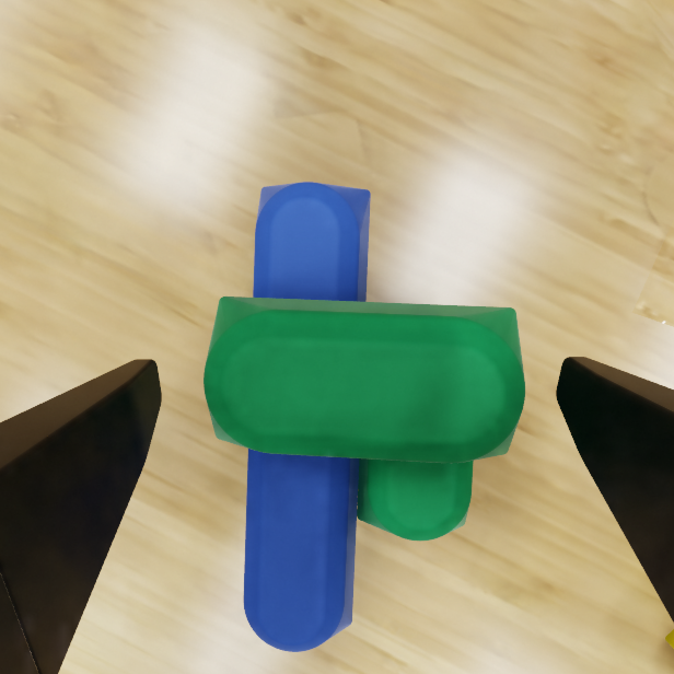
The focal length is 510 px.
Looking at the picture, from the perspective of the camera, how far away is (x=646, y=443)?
0.09 metres

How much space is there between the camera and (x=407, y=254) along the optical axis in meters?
0.22

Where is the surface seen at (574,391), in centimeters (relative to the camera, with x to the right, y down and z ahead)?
(4.9, 1.1, 10.4)

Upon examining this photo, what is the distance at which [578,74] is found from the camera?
0.698 ft

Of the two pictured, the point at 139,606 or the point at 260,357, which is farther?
the point at 139,606

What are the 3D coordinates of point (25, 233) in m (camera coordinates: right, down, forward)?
(-0.140, -0.046, 0.229)

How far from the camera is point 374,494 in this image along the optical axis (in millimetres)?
131

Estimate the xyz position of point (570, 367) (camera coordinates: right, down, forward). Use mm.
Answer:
(49, 6, 106)

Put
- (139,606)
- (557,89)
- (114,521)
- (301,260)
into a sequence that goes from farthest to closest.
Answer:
(139,606)
(557,89)
(301,260)
(114,521)

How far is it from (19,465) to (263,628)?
0.09 meters

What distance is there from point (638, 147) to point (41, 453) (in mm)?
239

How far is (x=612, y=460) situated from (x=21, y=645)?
97 millimetres

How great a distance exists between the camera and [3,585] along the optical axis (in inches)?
2.47

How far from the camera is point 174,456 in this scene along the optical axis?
0.23m

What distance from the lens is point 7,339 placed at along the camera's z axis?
23.2 cm

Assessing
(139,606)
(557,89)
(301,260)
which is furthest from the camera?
(139,606)

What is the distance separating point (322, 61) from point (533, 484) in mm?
204

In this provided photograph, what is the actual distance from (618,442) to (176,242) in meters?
0.19

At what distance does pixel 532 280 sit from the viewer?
0.716ft

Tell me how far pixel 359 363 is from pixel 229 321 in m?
0.03

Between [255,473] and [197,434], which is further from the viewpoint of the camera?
[197,434]

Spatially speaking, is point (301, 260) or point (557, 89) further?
point (557, 89)

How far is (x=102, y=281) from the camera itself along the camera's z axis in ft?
0.75
